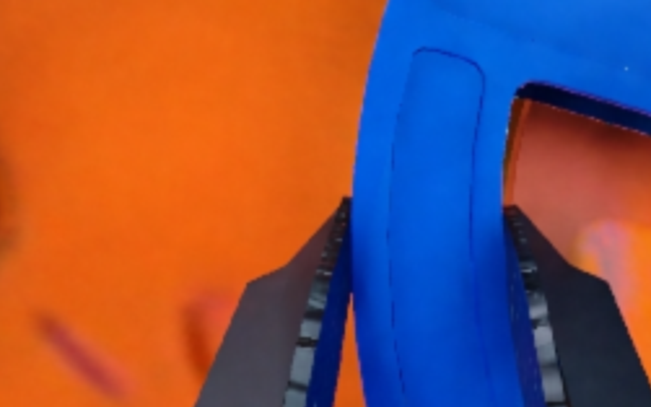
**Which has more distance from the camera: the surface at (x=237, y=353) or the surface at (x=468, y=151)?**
the surface at (x=468, y=151)

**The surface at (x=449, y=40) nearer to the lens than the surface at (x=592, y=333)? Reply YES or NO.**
NO

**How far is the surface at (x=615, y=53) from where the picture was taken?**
10.6 cm

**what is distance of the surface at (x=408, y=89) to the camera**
10.9 cm

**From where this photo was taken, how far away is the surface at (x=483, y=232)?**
10.7 cm

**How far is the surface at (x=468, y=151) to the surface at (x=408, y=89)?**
1.8 cm

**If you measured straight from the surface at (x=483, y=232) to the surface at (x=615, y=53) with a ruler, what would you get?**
4.8 cm

